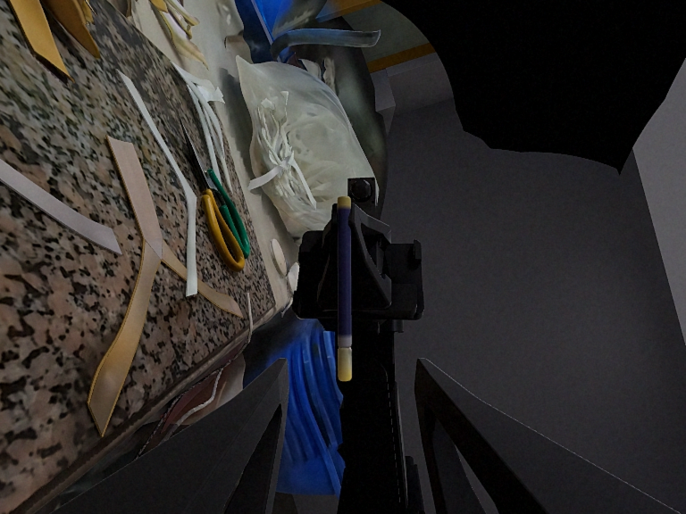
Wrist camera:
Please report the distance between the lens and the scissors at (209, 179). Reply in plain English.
From where the picture was taken, the scissors at (209, 179) is about 43.0 centimeters away.

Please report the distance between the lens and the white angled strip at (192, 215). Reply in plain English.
From where the picture was taken, the white angled strip at (192, 215) is about 37.4 centimeters away.

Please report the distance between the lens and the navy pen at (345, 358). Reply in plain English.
From where the picture was taken, the navy pen at (345, 358) is about 20.3 centimeters away.

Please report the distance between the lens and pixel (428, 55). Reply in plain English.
From where the picture was taken, pixel (428, 55) is about 166.2 centimeters away.

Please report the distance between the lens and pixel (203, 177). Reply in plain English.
From where the picture was taken, pixel (203, 177) is about 41.9 centimeters away.

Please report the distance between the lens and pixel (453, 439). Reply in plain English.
From where the picture was taken, pixel (453, 439) is about 8.4 centimeters away.

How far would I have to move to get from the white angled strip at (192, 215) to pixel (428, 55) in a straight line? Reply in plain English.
Between the white angled strip at (192, 215) and pixel (428, 55), the distance is 166.2 centimeters.

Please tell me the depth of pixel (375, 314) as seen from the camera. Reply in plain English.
In camera coordinates, pixel (375, 314) has a depth of 27.3 centimeters.

